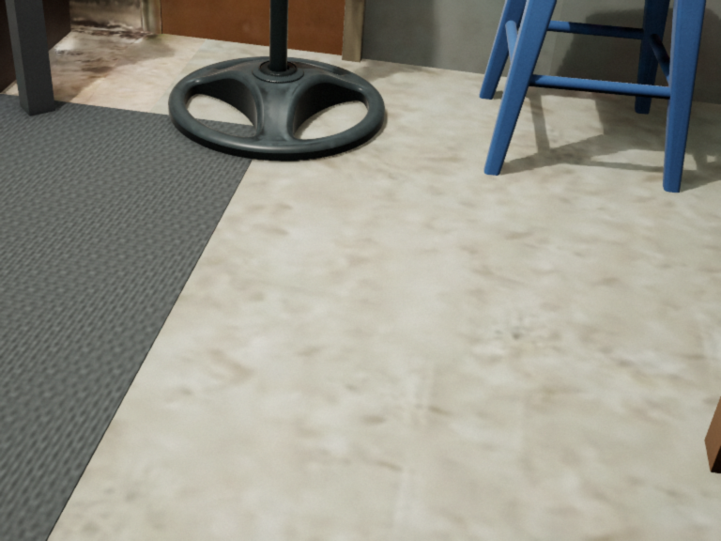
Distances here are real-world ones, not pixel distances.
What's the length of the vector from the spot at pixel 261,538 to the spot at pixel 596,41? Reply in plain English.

Straight-line distance, the spot at pixel 261,538 to the spot at pixel 596,41: 1.46m.

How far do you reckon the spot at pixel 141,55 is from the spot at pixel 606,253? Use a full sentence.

The actual distance between the spot at pixel 141,55 and the spot at pixel 606,253 is close to 1.15m.

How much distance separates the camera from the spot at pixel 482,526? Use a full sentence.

The estimated depth of the spot at pixel 482,526 from the camera is 1.14m.

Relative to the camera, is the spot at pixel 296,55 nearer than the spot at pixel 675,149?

no

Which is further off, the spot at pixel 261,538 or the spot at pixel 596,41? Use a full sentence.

Between the spot at pixel 596,41 and the spot at pixel 261,538, the one that lies farther from the camera is the spot at pixel 596,41.

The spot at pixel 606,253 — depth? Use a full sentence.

From the lens, the spot at pixel 606,253 is about 1.65m away.

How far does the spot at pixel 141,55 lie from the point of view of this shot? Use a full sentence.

Seen from the camera, the spot at pixel 141,55 lies at a depth of 2.20m.

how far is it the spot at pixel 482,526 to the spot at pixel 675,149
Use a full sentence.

Between the spot at pixel 482,526 and the spot at pixel 675,149, the distance is 0.94m.

